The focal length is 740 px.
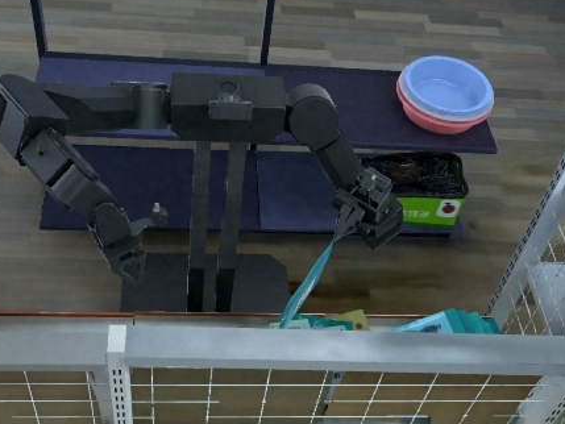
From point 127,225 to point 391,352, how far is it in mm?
535

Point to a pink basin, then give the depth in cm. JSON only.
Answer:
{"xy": [412, 112], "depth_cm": 285.5}

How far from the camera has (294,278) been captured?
10.135ft

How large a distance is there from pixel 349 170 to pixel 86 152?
181.0cm

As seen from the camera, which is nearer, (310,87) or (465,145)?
(310,87)

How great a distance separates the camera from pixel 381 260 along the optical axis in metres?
3.212

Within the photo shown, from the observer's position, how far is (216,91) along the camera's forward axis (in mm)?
1700

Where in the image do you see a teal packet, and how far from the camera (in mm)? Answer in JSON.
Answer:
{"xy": [293, 304], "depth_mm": 1509}

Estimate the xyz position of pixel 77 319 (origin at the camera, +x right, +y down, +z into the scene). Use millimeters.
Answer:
(-490, 256, 1768)

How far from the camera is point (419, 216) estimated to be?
3.184 metres

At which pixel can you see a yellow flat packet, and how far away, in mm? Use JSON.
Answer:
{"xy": [360, 325], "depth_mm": 1799}

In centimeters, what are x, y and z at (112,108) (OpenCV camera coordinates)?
(-36.1, -22.0, 157.9)

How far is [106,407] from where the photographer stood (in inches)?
64.06

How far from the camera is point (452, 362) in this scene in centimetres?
137.8

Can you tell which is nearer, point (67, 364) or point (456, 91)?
point (67, 364)

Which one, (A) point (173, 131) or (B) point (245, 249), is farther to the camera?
(B) point (245, 249)

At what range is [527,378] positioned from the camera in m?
1.555

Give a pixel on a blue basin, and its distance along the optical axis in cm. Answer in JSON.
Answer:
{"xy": [443, 86], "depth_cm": 304.7}

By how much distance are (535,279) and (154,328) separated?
98.9 cm

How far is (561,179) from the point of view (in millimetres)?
1669

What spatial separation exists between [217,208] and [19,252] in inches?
32.63
